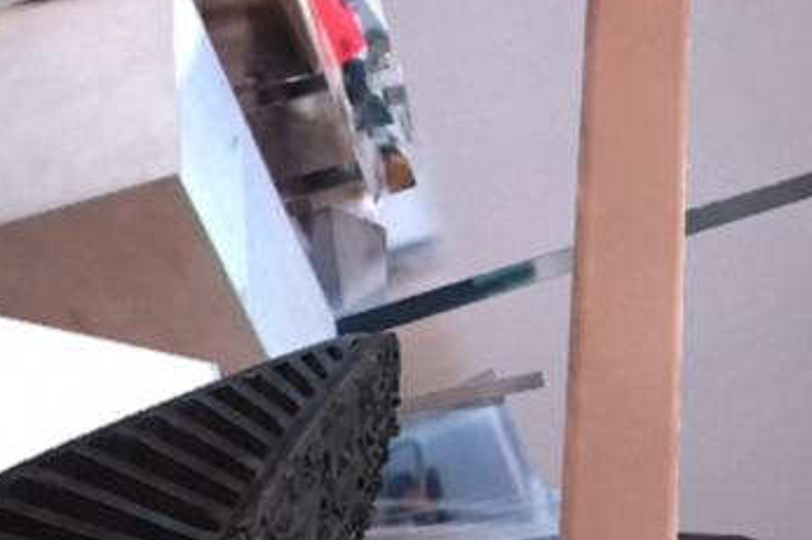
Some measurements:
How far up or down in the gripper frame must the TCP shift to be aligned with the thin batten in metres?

up 0.019 m

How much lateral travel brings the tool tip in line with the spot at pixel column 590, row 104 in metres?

left 0.005 m

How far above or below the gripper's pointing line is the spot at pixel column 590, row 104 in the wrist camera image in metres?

up 0.016 m

